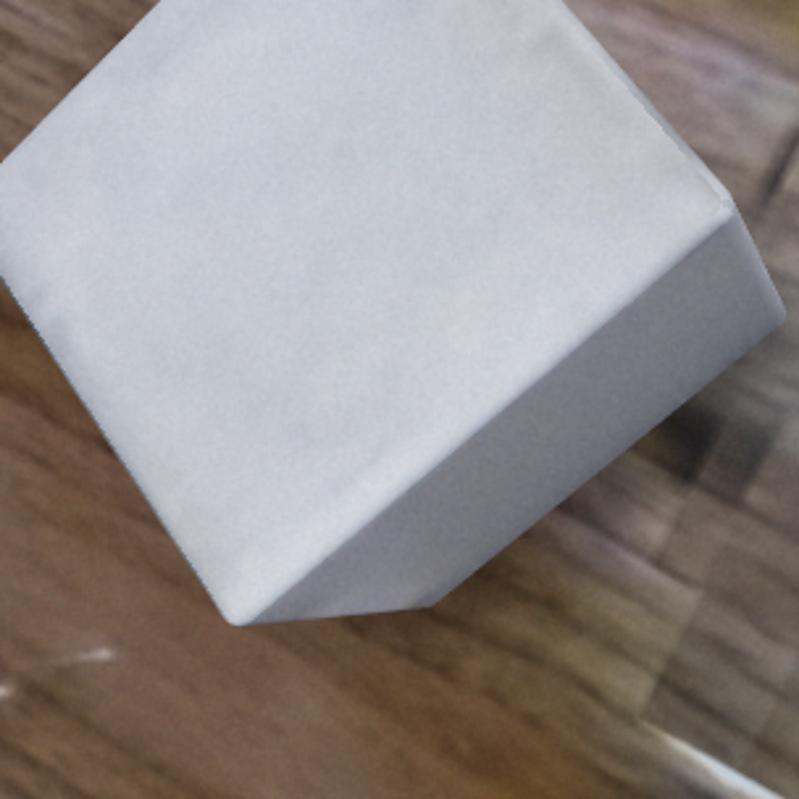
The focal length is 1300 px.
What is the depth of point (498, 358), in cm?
10.4
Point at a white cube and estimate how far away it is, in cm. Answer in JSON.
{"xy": [458, 295], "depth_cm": 10.6}
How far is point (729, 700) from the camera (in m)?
0.145
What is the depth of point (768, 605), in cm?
14.4
